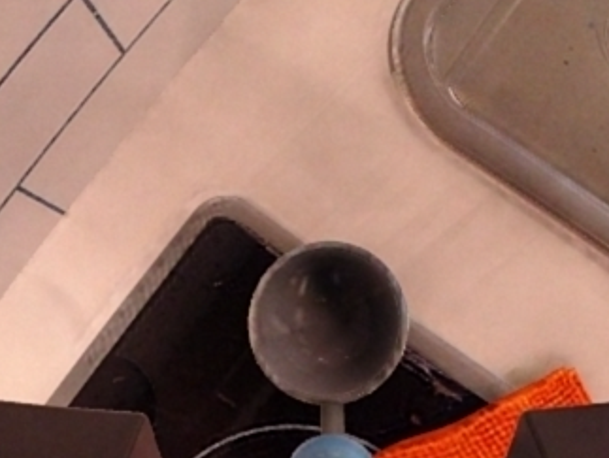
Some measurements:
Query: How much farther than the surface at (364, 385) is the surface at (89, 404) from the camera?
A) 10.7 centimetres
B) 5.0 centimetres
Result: B
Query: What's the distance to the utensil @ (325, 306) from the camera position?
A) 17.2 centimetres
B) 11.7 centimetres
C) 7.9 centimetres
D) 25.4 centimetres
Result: A
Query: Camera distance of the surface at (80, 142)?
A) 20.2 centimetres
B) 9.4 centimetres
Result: A
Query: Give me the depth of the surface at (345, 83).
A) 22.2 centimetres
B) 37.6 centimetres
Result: A
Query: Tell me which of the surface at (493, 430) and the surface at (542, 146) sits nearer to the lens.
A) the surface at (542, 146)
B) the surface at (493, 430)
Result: B
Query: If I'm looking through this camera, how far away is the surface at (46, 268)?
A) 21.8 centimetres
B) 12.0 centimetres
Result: A
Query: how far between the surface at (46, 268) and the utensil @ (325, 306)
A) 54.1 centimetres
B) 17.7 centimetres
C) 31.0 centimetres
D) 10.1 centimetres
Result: D
